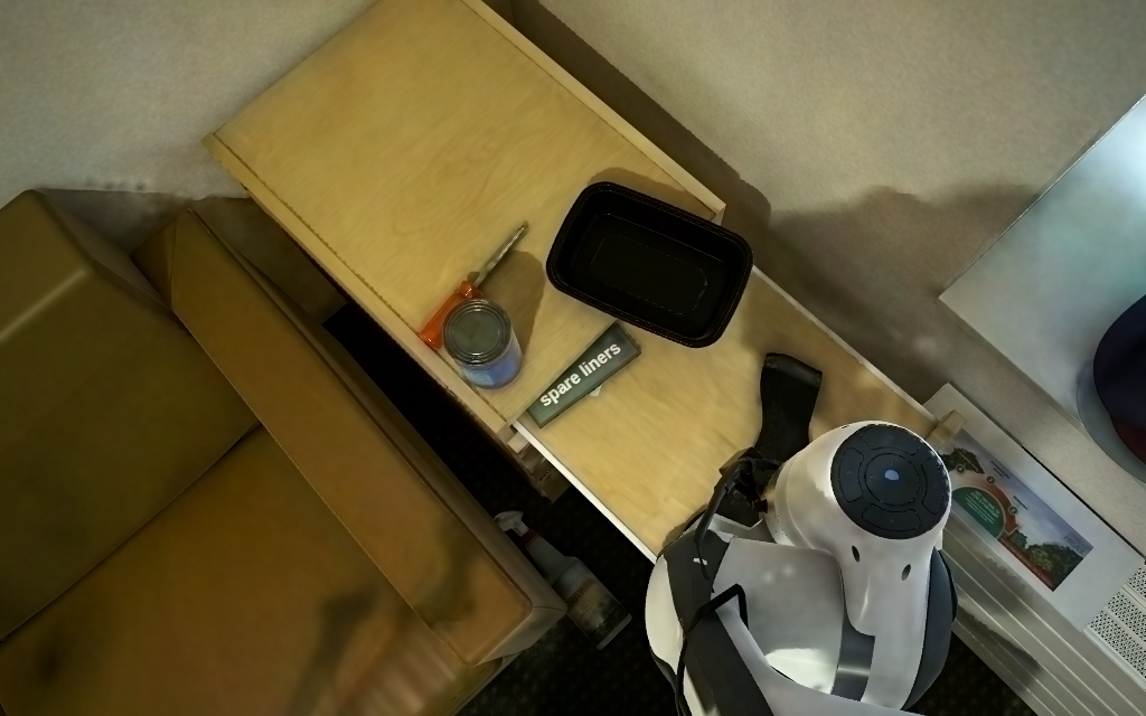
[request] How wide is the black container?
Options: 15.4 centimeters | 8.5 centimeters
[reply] 15.4 centimeters
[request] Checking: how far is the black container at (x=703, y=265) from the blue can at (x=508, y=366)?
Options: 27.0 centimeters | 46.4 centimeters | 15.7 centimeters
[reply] 27.0 centimeters
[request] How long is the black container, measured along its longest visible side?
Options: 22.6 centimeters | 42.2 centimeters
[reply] 22.6 centimeters
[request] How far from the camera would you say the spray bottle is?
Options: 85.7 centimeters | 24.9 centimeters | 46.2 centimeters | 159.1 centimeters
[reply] 159.1 centimeters
